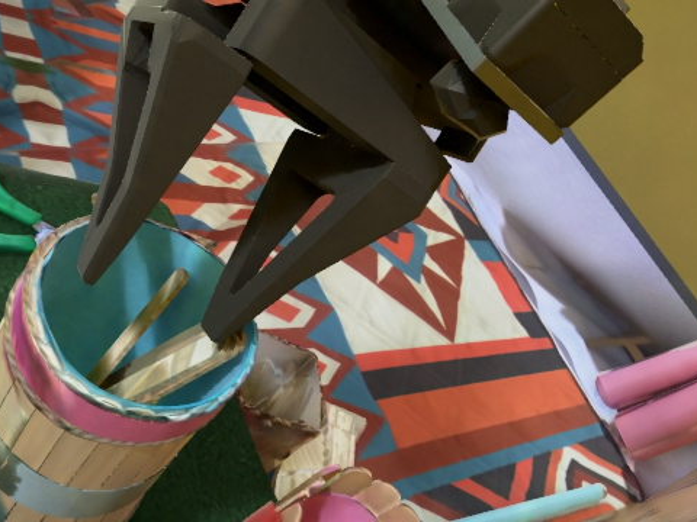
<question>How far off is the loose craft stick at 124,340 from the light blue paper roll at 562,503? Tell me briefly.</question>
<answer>Looks like 850 millimeters.</answer>
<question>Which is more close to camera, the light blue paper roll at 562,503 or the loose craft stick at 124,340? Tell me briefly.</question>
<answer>The loose craft stick, I think.</answer>
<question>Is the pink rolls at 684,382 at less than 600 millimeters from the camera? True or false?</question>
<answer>false</answer>
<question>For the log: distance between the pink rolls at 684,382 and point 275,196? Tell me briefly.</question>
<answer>Straight line: 1113 millimeters.</answer>
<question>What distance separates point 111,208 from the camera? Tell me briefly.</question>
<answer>189 millimeters, roughly.</answer>
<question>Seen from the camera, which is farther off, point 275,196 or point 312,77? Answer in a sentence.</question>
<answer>Point 275,196, it's more distant.</answer>
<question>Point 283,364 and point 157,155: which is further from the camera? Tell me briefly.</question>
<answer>point 283,364</answer>
